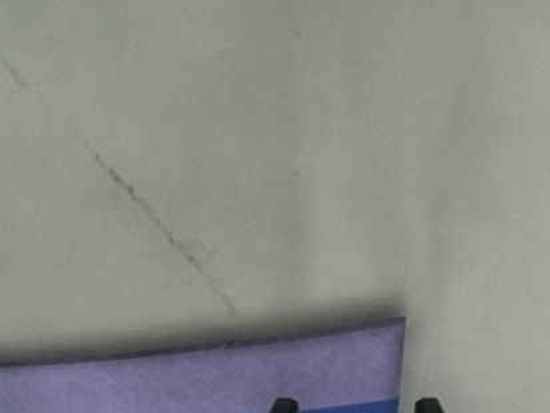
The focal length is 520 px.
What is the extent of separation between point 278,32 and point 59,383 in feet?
0.470

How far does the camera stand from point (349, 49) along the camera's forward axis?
0.401 ft

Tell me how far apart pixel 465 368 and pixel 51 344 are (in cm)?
14.4

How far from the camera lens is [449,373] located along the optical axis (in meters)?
0.148

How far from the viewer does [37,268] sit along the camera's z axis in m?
0.163

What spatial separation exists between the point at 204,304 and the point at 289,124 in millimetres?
61

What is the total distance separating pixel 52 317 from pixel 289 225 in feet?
0.309

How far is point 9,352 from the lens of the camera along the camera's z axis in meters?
0.180

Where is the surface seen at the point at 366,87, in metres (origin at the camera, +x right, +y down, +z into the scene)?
(0.022, -0.030, 0.125)

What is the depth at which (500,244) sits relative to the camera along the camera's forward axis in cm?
13.1

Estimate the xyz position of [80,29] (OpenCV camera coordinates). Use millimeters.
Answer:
(-56, -49, 133)

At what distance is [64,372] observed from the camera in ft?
0.559

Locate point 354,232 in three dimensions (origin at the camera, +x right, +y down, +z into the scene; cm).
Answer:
(2.2, 0.7, 13.8)

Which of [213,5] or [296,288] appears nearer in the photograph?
[213,5]

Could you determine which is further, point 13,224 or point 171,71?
point 13,224

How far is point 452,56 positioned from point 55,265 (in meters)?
0.136

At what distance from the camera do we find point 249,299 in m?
0.151

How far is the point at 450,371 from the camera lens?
0.485 feet

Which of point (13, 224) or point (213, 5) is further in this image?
point (13, 224)

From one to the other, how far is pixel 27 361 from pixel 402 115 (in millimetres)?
159

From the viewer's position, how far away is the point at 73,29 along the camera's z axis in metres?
0.133
